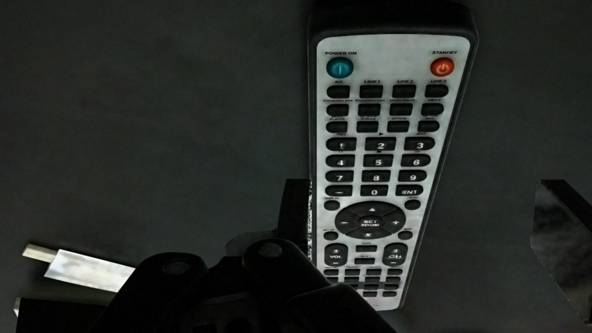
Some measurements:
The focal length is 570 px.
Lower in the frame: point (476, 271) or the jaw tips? point (476, 271)
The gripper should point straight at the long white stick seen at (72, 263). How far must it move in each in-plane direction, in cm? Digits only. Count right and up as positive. (-16.2, -9.3)
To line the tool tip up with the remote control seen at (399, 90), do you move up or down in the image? up
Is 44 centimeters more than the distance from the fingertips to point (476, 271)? yes
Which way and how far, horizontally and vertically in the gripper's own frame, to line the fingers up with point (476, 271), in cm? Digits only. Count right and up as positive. (6.1, -11.0)
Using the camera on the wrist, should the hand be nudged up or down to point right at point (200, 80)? up
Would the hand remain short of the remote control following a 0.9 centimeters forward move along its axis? yes
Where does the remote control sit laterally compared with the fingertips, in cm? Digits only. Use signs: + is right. -0.4
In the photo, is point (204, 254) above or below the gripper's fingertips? below
